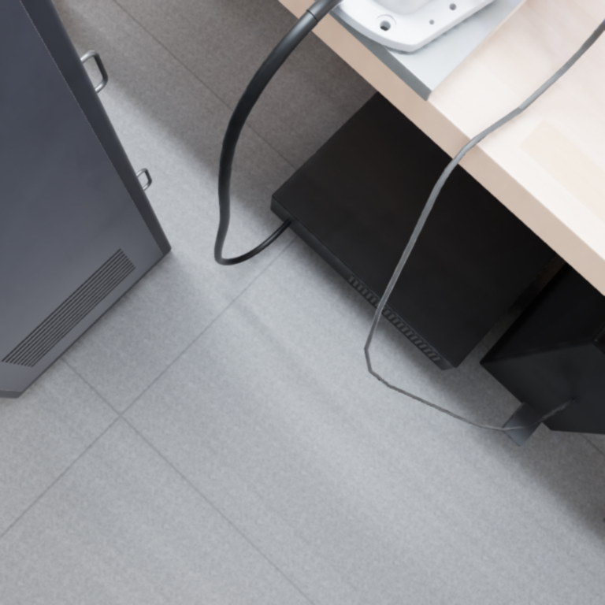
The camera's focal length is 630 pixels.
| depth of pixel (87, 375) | 121 centimetres |
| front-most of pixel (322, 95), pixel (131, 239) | pixel (131, 239) |
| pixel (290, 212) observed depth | 120 centimetres |
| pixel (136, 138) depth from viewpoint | 129 centimetres |
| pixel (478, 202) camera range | 124 centimetres |
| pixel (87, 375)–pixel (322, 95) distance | 76 centimetres |
